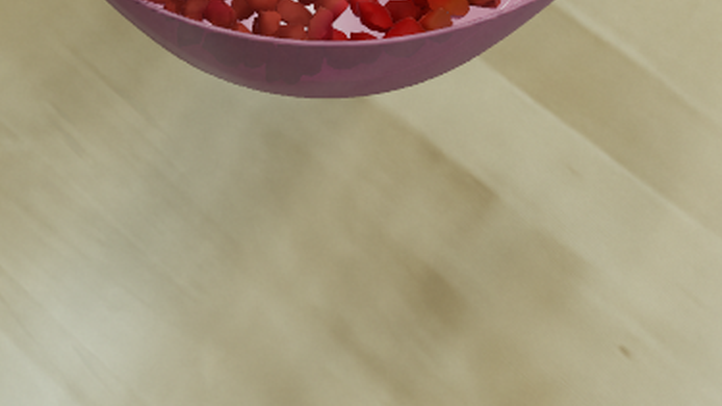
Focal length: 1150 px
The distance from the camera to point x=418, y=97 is 301 mm.
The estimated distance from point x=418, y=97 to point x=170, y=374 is 95 mm.
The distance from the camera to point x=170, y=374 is 273 mm.
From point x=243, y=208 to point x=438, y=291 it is 52 mm.
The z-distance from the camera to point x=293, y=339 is 278 mm.
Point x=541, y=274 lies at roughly 288 mm from the camera.
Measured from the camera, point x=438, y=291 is 284 mm away.
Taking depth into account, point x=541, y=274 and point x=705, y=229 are 43 mm apart.
